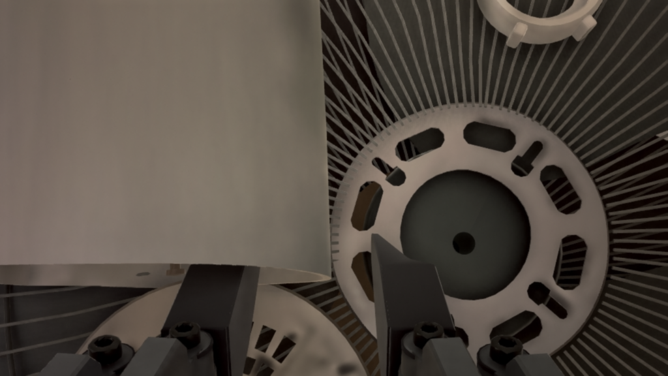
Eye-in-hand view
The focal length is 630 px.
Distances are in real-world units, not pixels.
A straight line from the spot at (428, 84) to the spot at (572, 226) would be 7.7 cm long.
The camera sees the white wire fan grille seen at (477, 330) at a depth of 20.7 cm.
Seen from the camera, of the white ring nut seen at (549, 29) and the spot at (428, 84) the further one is the spot at (428, 84).
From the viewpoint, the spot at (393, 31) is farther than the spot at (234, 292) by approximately 12.0 cm.
